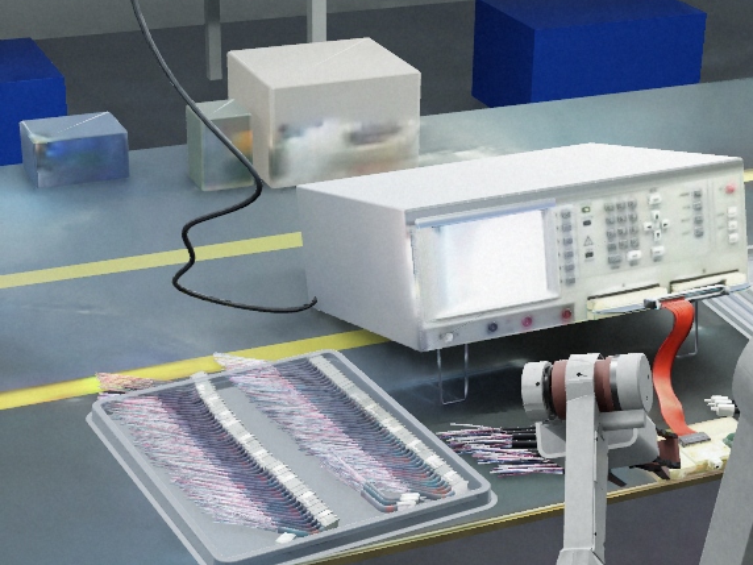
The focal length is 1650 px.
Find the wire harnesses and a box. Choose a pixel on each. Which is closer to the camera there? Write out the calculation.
Wire harnesses: pixel (344, 427), depth ≈ 177.3 cm
Box: pixel (82, 152), depth ≈ 241.4 cm
Compare the depths: 177.3 < 241.4
Closer: wire harnesses
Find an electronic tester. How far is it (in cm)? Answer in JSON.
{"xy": [672, 220], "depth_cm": 184.8}
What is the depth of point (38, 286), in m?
2.104
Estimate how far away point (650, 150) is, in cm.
202.7
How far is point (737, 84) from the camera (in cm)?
295.9
